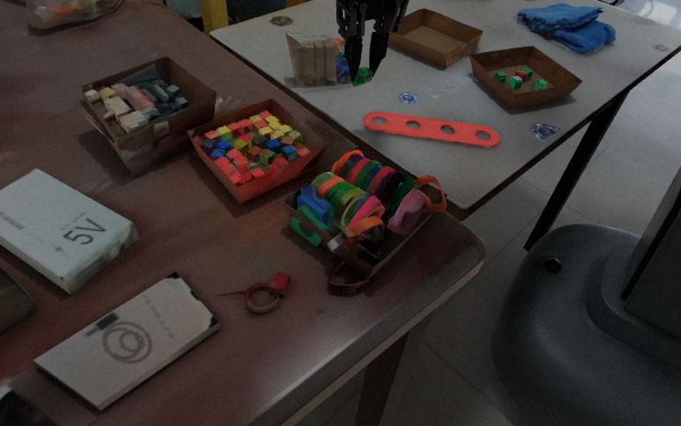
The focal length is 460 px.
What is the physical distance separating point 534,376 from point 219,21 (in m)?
0.97

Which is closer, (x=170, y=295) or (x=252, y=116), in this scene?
(x=170, y=295)

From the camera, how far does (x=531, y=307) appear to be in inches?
40.68

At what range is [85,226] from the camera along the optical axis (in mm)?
477

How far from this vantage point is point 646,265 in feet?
2.88

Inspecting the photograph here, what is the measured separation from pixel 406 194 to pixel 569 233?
33.83 inches

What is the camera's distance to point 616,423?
2.940 feet

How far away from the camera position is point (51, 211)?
19.16 inches

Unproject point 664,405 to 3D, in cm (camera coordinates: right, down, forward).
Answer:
(61.9, 36.7, 89.2)

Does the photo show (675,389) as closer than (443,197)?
No

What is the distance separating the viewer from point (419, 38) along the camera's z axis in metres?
0.88

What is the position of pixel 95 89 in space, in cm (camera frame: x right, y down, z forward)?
(-32.0, -16.2, 59.0)

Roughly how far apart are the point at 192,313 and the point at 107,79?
357 millimetres

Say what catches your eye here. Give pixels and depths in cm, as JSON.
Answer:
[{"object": "blue cloth", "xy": [572, 28], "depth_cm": 91.0}, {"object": "small white box", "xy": [69, 228], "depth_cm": 47.3}, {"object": "flat white box", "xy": [137, 337], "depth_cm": 41.5}]

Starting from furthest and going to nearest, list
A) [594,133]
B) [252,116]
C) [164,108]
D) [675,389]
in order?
[594,133]
[675,389]
[252,116]
[164,108]

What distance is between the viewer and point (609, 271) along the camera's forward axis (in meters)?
1.01

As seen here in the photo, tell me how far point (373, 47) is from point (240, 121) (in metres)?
0.20

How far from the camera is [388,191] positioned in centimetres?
50.5
